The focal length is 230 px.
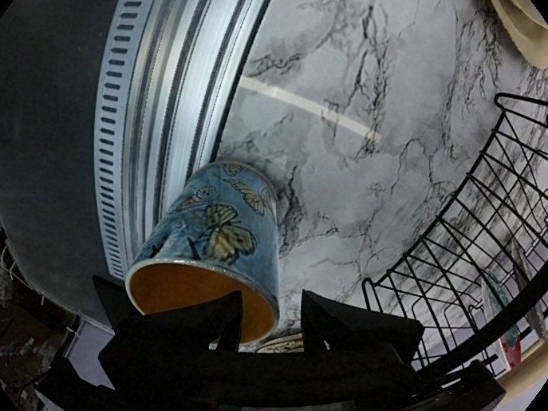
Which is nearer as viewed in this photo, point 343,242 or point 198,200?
point 198,200

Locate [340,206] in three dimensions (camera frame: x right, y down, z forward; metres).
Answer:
(0.062, 0.001, 0.206)

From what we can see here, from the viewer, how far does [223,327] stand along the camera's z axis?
76mm

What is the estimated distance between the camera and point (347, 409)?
2.6 centimetres

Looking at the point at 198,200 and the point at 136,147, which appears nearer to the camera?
the point at 198,200

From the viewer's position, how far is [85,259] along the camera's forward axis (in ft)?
0.86

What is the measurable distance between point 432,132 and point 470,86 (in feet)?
0.22

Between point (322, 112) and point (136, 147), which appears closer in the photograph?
point (322, 112)

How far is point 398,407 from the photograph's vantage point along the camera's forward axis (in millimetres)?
28

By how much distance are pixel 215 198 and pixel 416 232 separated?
22.6 centimetres

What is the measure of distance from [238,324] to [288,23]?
0.634 feet

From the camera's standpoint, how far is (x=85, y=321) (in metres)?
0.41

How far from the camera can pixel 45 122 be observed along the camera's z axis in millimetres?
150

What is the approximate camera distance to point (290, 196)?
20.0 cm

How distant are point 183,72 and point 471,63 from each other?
0.861 ft

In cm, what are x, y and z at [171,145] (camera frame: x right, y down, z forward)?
(-8.8, -5.1, 17.5)

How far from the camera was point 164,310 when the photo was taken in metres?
0.13
